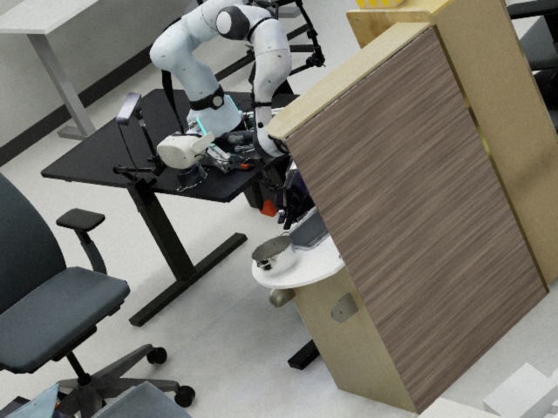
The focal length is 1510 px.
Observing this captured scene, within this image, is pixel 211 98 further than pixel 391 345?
Yes

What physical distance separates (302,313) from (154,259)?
1.753 metres

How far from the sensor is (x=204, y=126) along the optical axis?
16.408ft

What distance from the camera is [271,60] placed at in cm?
457.8

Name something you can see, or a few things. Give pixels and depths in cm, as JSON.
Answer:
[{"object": "dark container", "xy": [187, 181], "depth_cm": 487.2}, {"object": "white vr headset", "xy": [172, 154], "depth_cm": 485.2}, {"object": "silver pot", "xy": [275, 248], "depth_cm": 448.9}]

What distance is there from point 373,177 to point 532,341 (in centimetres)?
75.2

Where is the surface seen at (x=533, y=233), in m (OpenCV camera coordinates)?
(0.794, 0.078, 4.724)

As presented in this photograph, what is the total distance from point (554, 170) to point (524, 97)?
270 millimetres

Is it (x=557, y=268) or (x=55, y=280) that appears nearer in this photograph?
(x=557, y=268)

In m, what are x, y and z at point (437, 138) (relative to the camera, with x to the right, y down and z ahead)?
(0.465, -0.209, 4.444)

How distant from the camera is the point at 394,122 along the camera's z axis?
4.343 metres

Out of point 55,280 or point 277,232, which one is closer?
point 55,280

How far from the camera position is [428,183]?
444.1 centimetres

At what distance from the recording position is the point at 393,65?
4321mm

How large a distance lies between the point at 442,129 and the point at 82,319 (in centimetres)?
136.1

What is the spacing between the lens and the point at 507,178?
4637 mm

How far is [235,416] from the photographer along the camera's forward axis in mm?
4955

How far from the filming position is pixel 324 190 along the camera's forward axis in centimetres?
421.8
